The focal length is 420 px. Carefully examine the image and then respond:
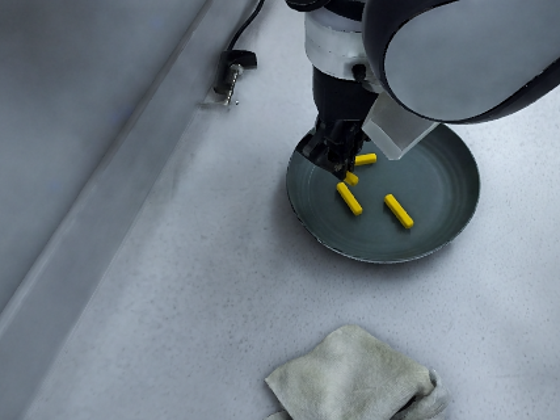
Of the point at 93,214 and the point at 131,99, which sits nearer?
the point at 93,214

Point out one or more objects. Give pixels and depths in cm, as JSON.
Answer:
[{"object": "yellow stick", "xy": [395, 205], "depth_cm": 54.9}, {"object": "black clamp", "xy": [239, 59], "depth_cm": 73.1}]

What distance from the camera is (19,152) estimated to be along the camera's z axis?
0.432m

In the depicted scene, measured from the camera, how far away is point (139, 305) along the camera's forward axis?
0.544 metres

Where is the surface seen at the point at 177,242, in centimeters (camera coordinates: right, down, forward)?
(-14.0, 4.4, 58.5)

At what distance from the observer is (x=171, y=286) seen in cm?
55.1

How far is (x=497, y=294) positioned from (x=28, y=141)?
0.540 m

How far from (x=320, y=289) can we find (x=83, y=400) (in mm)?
302

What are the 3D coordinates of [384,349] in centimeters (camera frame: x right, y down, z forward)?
(11.3, 15.0, 45.4)

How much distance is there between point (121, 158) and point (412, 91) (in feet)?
1.445

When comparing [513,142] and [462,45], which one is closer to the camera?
[462,45]

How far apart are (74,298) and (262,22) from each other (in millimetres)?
590

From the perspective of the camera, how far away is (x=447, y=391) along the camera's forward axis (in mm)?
409

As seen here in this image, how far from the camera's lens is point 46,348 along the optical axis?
0.504 metres

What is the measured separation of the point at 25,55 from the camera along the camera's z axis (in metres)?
0.416

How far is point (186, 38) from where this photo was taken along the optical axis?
65.3 centimetres

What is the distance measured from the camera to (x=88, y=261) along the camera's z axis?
54.2 centimetres

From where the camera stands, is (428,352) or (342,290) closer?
(428,352)
